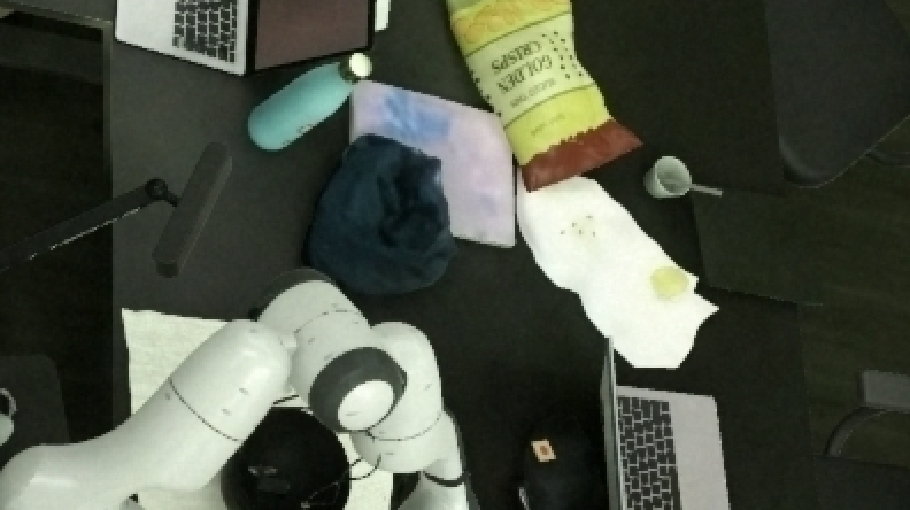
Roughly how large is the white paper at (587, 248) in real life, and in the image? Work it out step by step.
Real size ≈ 37.5 cm
Edge pixels: (517, 181), (691, 347)
Apparent size = √((691 − 517)² + (347 − 181)²) = 240 px
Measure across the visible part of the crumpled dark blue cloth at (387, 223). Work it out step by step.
Real size ≈ 23.7 cm
Edge pixels: (359, 296), (417, 149)
Apparent size = √((417 − 359)² + (296 − 149)²) = 158 px
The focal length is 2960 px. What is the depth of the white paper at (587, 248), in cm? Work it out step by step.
Depth = focal length × real size / apparent size = 2960 × 37.5 / 240 = 462.5 cm
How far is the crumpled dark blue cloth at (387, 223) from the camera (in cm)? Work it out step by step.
Depth = focal length × real size / apparent size = 2960 × 23.7 / 158 = 444.0 cm
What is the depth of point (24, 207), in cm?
479.8
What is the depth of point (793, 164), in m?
5.180
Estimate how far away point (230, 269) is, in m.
4.093
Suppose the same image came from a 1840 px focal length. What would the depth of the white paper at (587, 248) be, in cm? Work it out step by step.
Depth = focal length × real size / apparent size = 1840 × 37.5 / 240 = 287.5 cm
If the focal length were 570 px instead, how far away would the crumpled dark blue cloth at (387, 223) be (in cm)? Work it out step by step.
Depth = focal length × real size / apparent size = 570 × 23.7 / 158 = 85.5 cm
